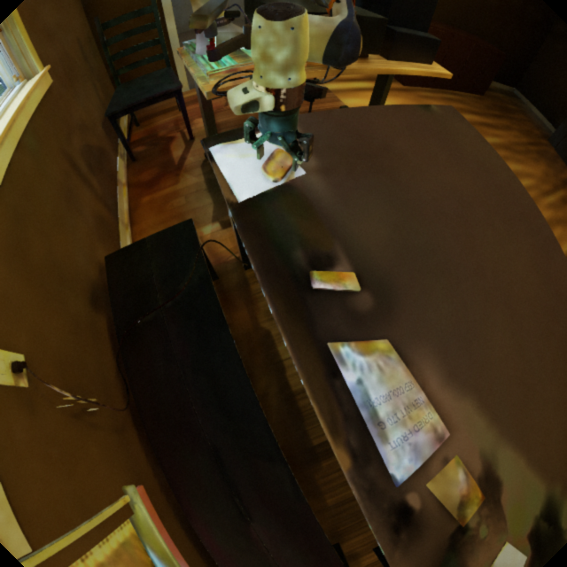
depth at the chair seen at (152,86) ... 117.7cm
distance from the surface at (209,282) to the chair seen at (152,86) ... 141.2cm
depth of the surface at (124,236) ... 125.8cm
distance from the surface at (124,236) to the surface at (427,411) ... 150.5cm
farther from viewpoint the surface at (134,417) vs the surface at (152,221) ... the surface at (152,221)
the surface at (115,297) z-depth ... 73.6cm
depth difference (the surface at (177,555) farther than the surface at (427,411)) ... 8.4cm
